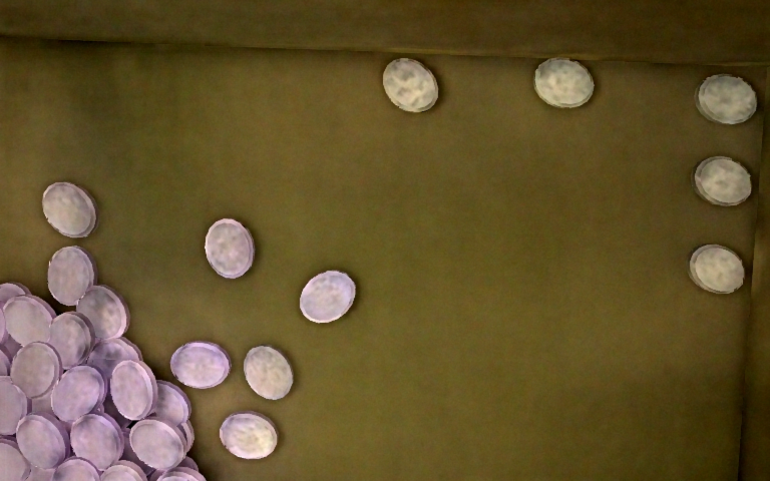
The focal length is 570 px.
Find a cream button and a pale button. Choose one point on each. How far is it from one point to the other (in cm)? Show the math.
Cream button: pixel (717, 275), depth ≈ 12.0 cm
Pale button: pixel (335, 289), depth ≈ 12.1 cm
Offset across the image ≈ 8.0 cm
Depth offset = 12.1 − 12.0 = 0.1 cm
Distance = √(offset across the image² + depth offset²) = √(8.0² + 0.1²) = 8.0 cm
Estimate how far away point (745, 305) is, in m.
0.12
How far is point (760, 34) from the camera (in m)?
0.10
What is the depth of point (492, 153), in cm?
12.1
